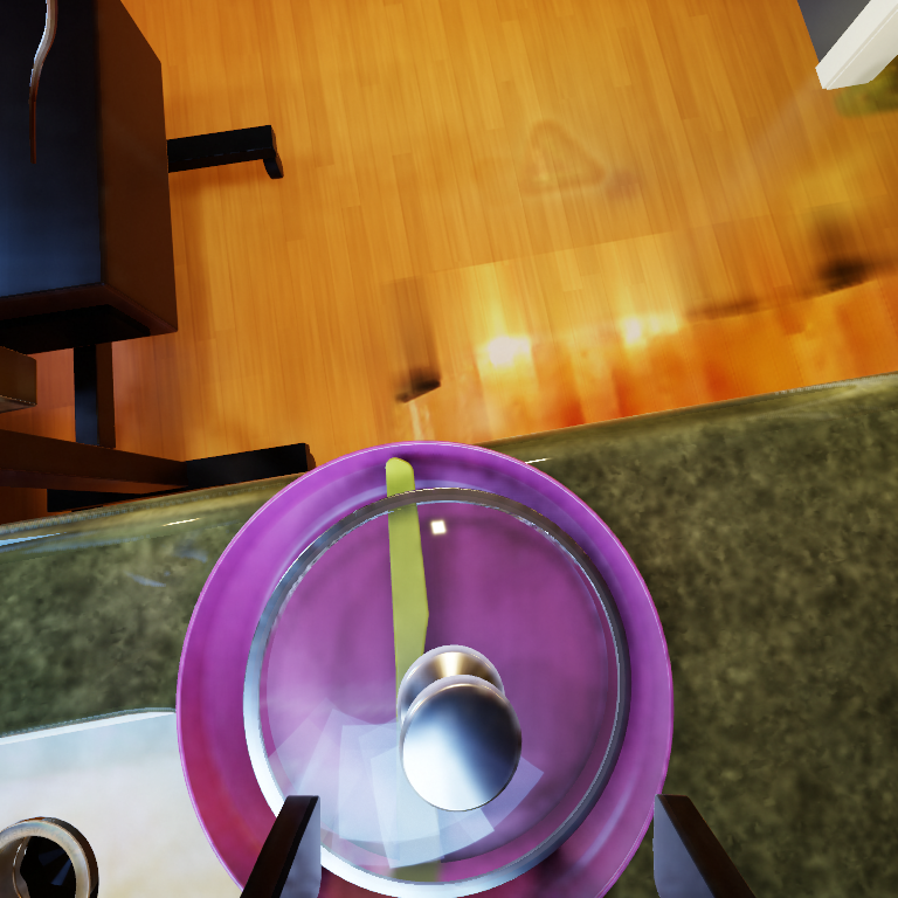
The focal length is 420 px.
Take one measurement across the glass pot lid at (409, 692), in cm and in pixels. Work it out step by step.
Real span ≈ 14.5 cm
Edge pixels: (243, 692), (631, 692)
Apparent span = 631 - 243 = 388 px
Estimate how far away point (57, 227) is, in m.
0.628
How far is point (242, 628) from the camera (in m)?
0.176
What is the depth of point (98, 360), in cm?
78.2
